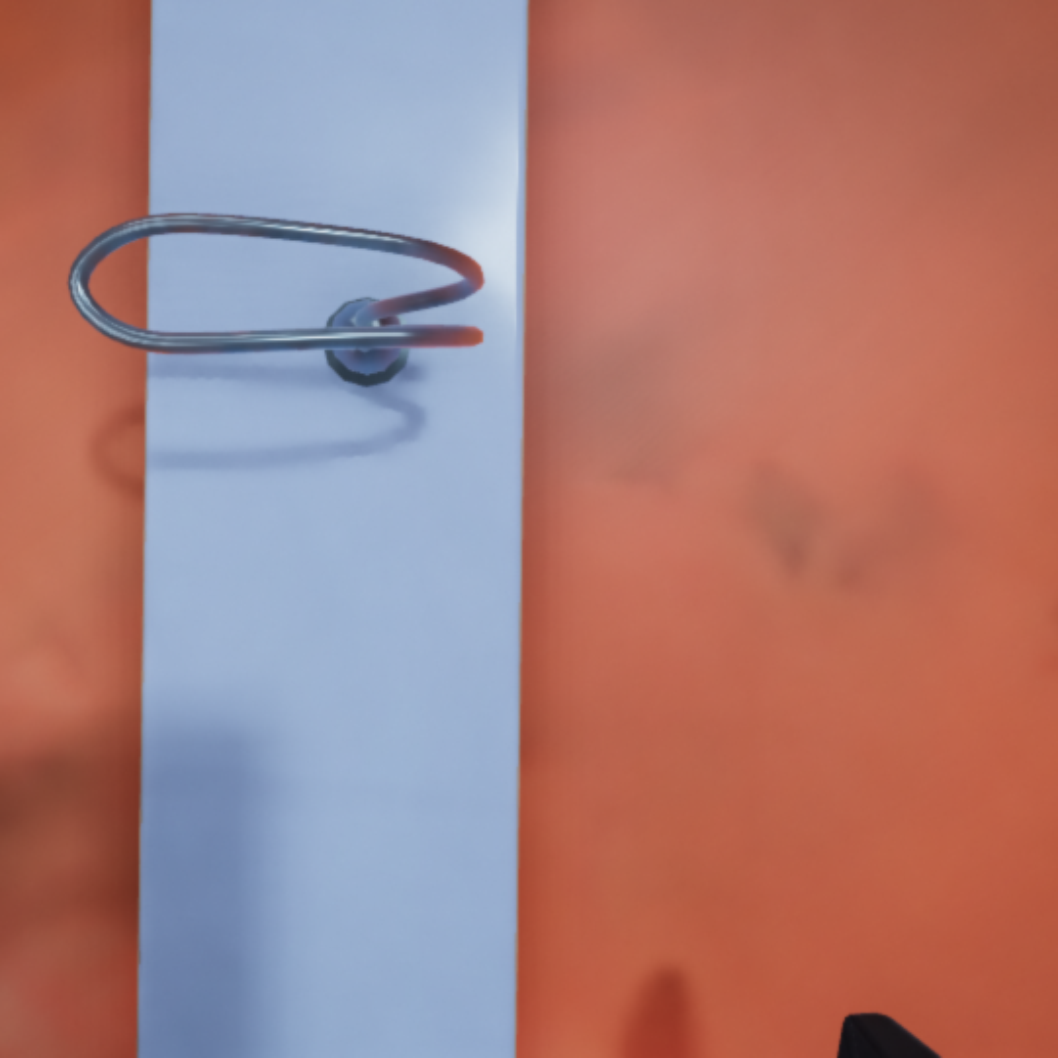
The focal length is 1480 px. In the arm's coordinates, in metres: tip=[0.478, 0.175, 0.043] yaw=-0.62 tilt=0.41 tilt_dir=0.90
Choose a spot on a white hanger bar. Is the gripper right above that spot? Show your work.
White hanger bar: pixel (309, 132)
Where the gripper would land: (385, 967)
Offset right in the picture ≈ -0.007 m
Offset up in the picture ≈ 0.075 m
Picture right, in the arm's axes = (cos(yaw), sin(yaw)) = (cos(-0.62), sin(-0.62)) = (0.814, -0.581)
Picture up, in the arm's axes = (-sin(yaw), cos(yaw)) = (0.581, 0.814)
Move = offset right × picture right + offset up × picture up = -0.007 × (0.814, -0.581) + 0.075 × (0.581, 0.814) = (0.038, 0.065) m
New position = tip + move = (0.478, 0.175) + (0.038, 0.065) = (0.516, 0.240) m
Distance to move = √(0.038² + 0.065²) = 0.075 m
Lined up (within 0.02 m)? 0.075 ≥ 0.02, so no
